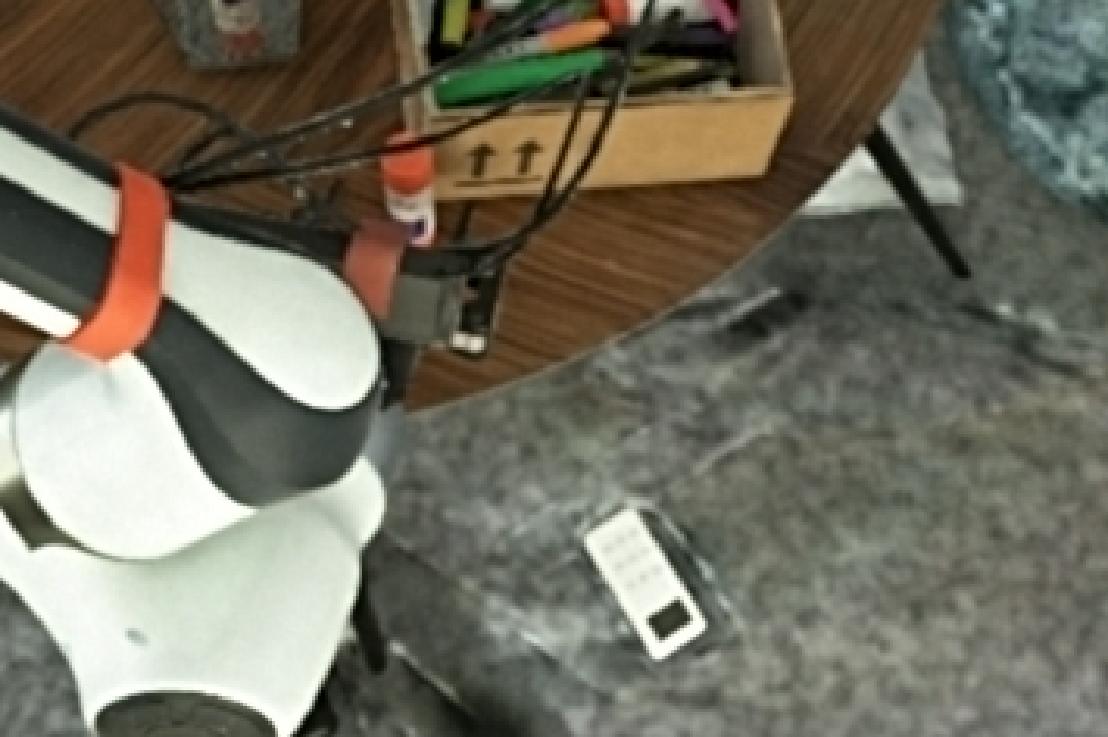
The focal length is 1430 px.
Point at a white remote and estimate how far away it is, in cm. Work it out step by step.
Pixel: (656, 619)
Opposite edges: (605, 522), (681, 642)
Size in the image = √((681 − 605)² + (642 − 522)²) = 142 px
Real size ≈ 12.7 cm
Distance from the camera = focal length × real size ÷ size in the image = 1430 × 12.7 ÷ 142 = 127.9 cm
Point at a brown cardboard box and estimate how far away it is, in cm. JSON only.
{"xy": [741, 132], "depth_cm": 89.1}
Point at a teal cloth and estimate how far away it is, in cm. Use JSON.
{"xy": [1050, 1], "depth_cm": 162.4}
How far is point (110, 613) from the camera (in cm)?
53.5
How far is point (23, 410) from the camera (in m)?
0.530
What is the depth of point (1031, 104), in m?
1.595
